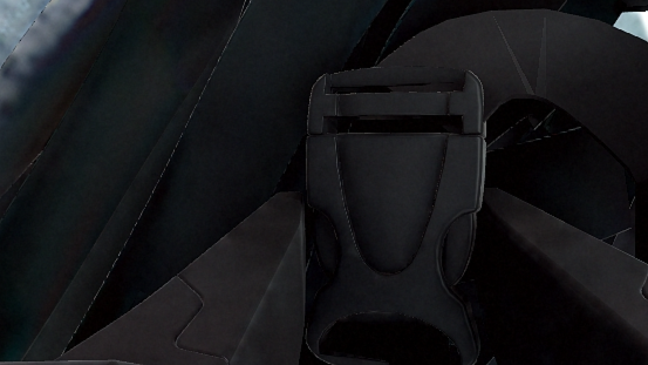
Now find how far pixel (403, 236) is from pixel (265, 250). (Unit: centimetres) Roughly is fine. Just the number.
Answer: 2
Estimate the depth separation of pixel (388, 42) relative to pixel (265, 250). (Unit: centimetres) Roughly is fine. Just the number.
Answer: 3
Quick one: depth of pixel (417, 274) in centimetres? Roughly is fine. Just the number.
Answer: 9
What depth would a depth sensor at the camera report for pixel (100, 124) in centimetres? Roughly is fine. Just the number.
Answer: 13
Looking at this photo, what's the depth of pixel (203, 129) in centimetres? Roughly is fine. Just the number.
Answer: 11
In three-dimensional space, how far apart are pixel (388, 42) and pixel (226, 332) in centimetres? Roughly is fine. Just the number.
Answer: 6
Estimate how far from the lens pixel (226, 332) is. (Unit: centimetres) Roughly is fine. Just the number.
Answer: 6
